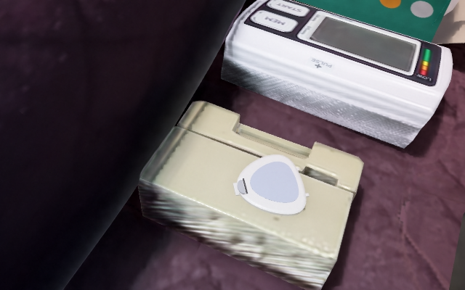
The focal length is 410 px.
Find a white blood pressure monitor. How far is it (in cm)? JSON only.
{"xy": [352, 74], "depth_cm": 23.6}
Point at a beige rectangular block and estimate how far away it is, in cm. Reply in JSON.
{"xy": [198, 161], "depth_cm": 20.7}
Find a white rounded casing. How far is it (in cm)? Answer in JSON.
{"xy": [272, 191], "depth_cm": 19.4}
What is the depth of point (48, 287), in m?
0.15
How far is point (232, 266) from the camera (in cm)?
21.0
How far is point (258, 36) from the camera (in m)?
0.25
